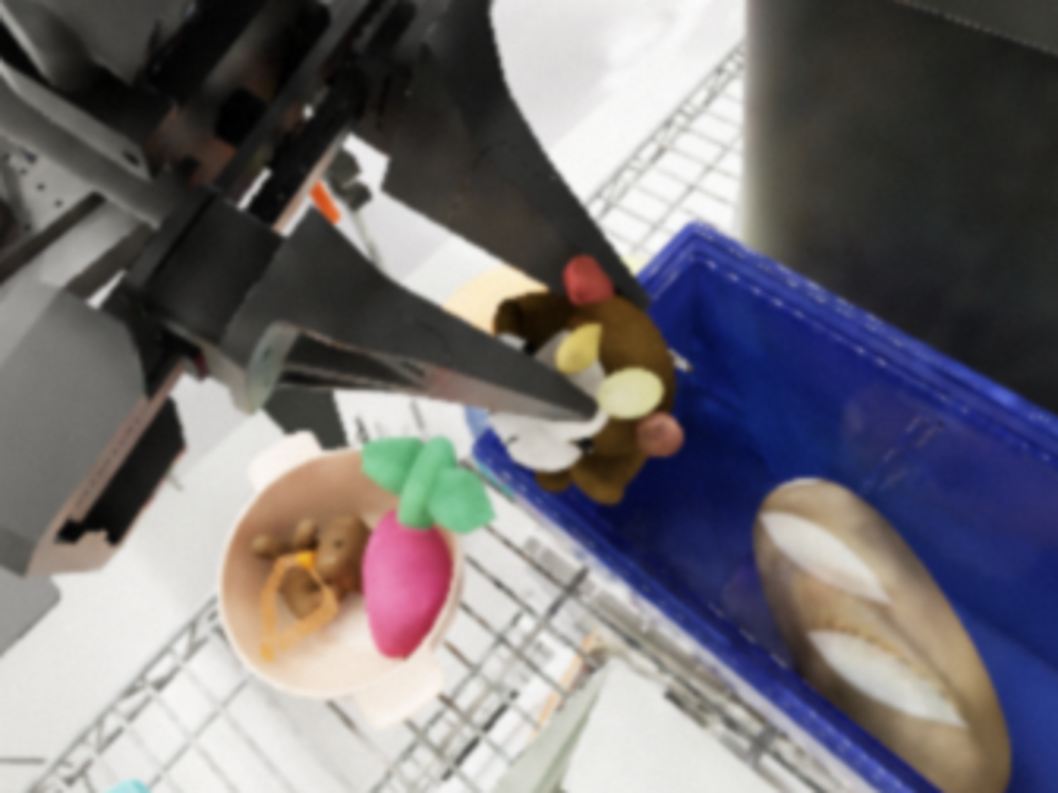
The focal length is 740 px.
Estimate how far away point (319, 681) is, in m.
0.358
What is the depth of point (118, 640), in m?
1.192
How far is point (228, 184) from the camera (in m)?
0.134
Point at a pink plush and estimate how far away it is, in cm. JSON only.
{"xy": [401, 539], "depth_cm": 34.2}
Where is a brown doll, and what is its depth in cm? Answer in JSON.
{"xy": [593, 354], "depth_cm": 15.9}
